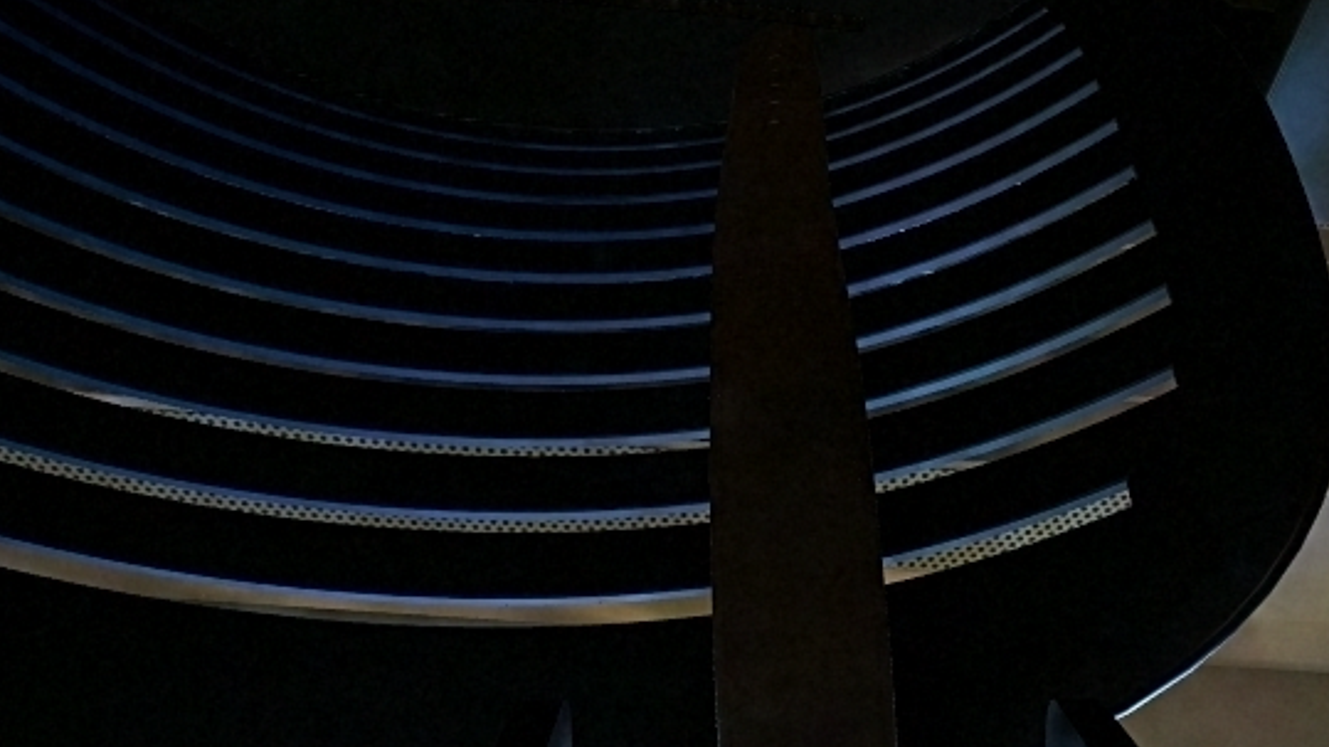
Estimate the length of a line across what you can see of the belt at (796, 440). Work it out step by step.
Real size ≈ 3.7 cm
Edge pixels: (710, 445), (869, 436)
Size in the image = √((869 - 710)² + (445 - 436)²) = 159 px
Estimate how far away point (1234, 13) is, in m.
0.39
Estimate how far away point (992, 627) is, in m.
0.25
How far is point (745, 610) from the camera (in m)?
0.23
